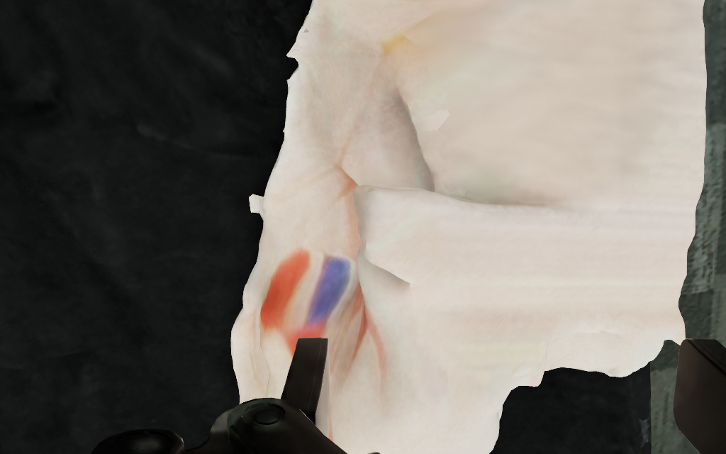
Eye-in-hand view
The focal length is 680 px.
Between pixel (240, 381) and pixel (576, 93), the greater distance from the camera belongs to pixel (240, 381).
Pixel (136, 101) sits 256 mm from the camera.
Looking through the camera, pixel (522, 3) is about 229 mm away.
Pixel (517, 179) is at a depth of 233 mm.
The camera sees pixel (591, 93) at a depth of 235 mm.
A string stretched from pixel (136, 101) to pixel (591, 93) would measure 167 mm.
